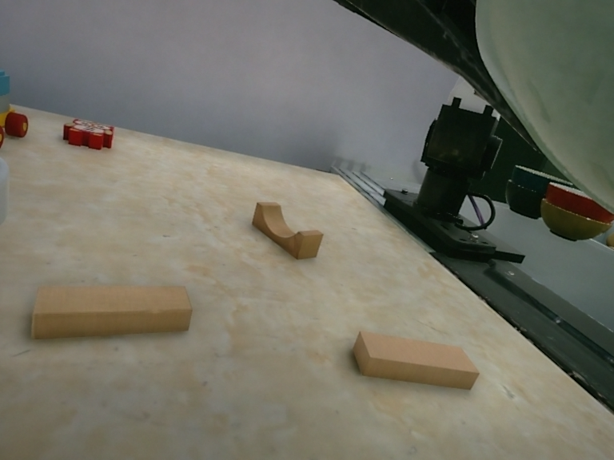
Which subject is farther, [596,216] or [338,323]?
[596,216]

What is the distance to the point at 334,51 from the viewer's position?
2.409ft

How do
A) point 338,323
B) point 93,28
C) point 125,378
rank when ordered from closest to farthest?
point 125,378, point 338,323, point 93,28

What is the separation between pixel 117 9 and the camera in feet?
2.04

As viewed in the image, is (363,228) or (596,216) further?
(596,216)

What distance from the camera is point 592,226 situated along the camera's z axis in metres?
0.71

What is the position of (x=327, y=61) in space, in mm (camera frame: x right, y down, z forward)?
(38, -314, 739)

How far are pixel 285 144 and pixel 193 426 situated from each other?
660 mm

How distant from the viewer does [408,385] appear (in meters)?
0.24

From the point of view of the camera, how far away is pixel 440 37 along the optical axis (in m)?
0.14

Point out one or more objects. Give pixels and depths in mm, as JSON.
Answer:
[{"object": "yellow bowl", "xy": [559, 227], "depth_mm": 748}, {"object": "brown wooden block", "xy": [296, 244], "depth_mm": 362}, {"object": "light wooden block", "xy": [121, 317], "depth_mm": 209}, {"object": "black bowl", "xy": [515, 199], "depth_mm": 869}, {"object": "dark blue bowl", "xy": [533, 180], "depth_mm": 834}]

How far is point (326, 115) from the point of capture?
781 mm

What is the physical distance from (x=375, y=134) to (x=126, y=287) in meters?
0.69

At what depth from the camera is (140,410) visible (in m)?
0.17

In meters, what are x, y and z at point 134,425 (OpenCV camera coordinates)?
(-0.073, 0.083, 0.168)

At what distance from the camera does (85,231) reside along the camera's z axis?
30.5 cm

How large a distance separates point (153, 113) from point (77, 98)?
12.0 centimetres

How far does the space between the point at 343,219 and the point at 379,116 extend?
0.38 meters
